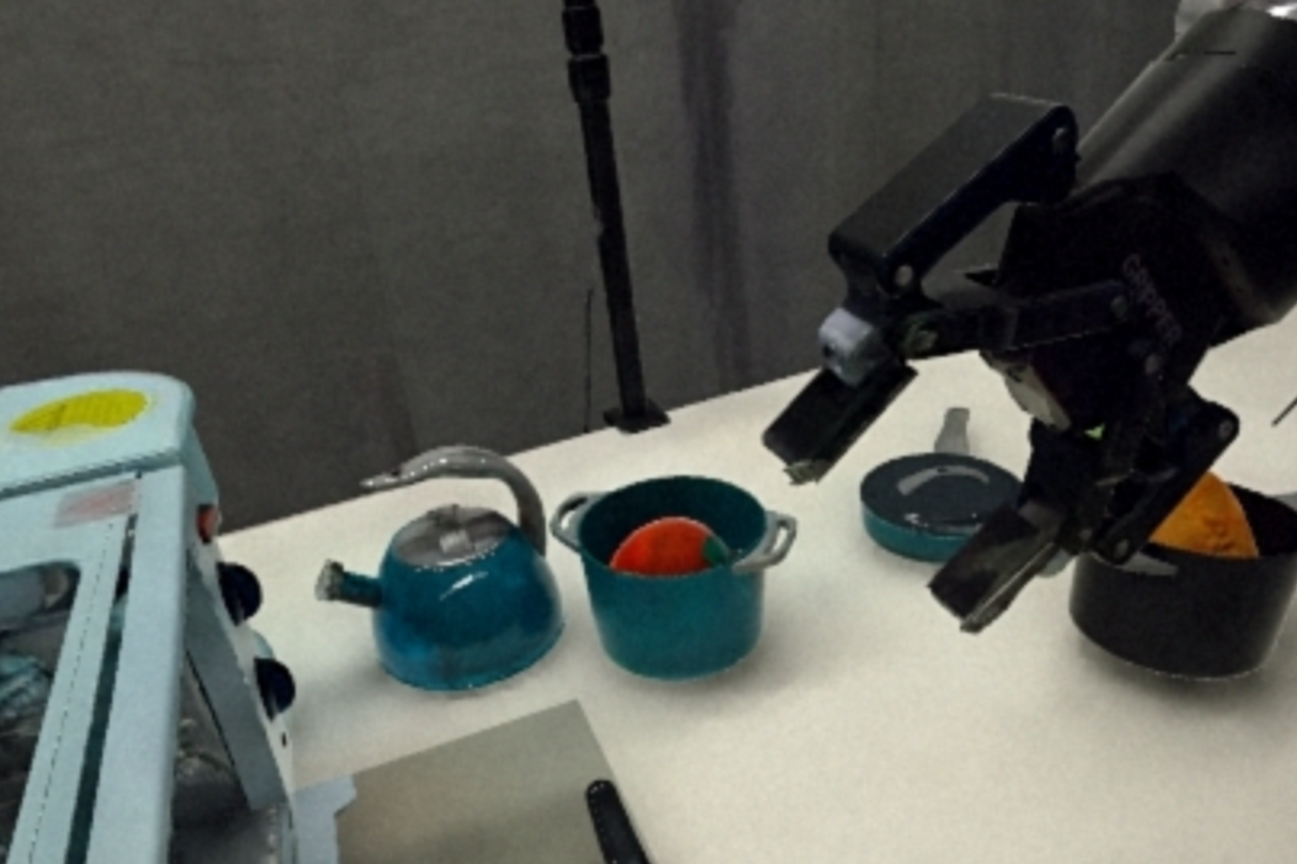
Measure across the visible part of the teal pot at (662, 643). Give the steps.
True size ≈ 12.0 cm
Opposite edges: (587, 594), (786, 557)
Size in the image = √((786 − 587)² + (594 − 557)²) = 202 px
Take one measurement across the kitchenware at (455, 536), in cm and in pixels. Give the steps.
True size ≈ 6.9 cm
Opposite edges: (398, 536), (506, 536)
Size in the image = 506 − 398 = 108 px
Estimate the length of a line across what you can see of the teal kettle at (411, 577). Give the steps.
True size ≈ 14.0 cm
Opposite edges: (318, 597), (545, 549)
Size in the image = √((545 − 318)² + (597 − 549)²) = 232 px
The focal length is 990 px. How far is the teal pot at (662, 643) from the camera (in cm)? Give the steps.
Depth = focal length × true size / size in the image = 990 × 12.0 / 202 = 58.8 cm
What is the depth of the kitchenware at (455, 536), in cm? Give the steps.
Depth = focal length × true size / size in the image = 990 × 6.9 / 108 = 63.2 cm
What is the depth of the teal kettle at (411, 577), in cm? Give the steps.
Depth = focal length × true size / size in the image = 990 × 14.0 / 232 = 59.7 cm
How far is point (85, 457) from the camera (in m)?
0.44
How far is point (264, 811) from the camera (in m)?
0.47
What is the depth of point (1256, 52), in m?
0.24
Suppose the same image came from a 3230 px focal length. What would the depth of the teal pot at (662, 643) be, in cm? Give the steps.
Depth = focal length × true size / size in the image = 3230 × 12.0 / 202 = 191.9 cm
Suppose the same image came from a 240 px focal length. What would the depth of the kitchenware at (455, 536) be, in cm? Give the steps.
Depth = focal length × true size / size in the image = 240 × 6.9 / 108 = 15.3 cm
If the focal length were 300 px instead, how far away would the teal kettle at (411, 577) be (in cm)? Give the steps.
Depth = focal length × true size / size in the image = 300 × 14.0 / 232 = 18.1 cm
